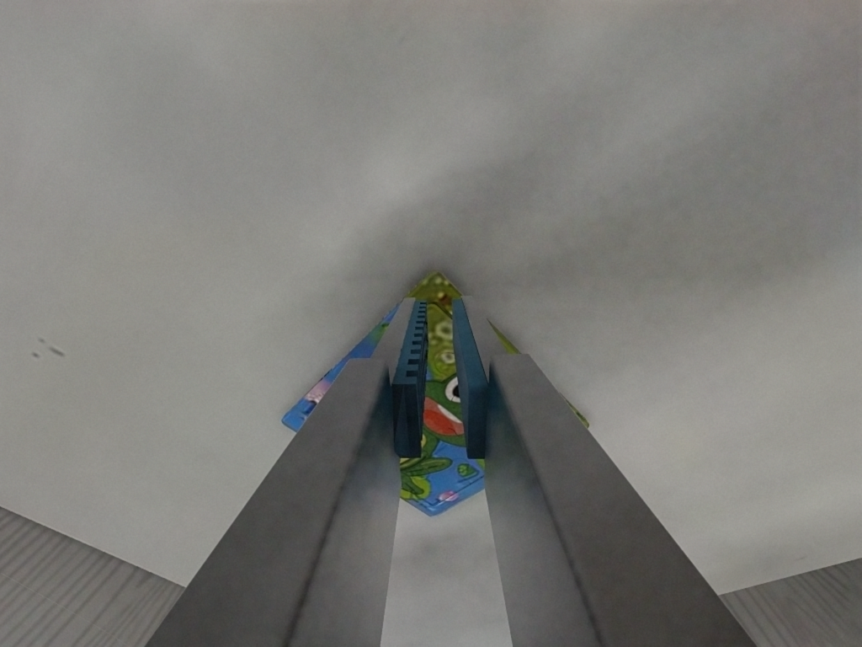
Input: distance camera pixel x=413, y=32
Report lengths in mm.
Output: It's about 102 mm away.
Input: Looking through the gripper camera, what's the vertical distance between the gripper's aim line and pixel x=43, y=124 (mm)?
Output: Just 71 mm up.
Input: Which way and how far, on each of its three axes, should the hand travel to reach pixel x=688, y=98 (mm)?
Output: Travel 102 mm to the right, 78 mm up and 54 mm forward.
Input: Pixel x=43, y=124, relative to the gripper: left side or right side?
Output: It's left for pixel x=43, y=124.
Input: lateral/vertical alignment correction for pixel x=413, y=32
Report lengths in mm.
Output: Just 10 mm to the left and 99 mm up.
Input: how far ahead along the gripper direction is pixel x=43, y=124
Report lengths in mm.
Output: 54 mm or so.
